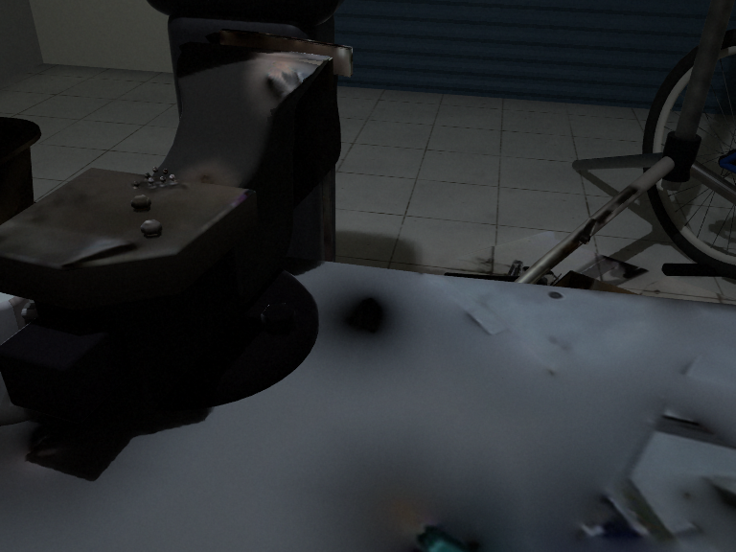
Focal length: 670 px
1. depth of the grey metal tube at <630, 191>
163.3 cm.
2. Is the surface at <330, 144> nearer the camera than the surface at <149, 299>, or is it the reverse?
The surface at <149, 299>.
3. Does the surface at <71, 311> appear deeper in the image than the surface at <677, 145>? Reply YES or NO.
NO.
